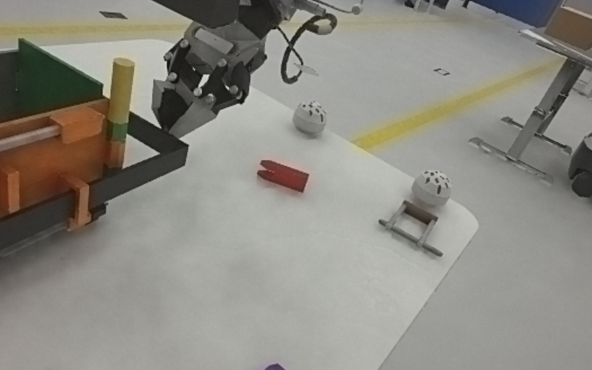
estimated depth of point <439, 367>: 130 centimeters
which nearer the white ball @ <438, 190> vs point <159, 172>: Point <159, 172>
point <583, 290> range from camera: 188 centimeters
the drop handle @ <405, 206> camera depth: 57 centimeters
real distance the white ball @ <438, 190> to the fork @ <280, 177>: 20 centimeters
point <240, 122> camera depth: 65 centimeters
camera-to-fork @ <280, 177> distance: 54 centimeters
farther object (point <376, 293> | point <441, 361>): Point <441, 361>
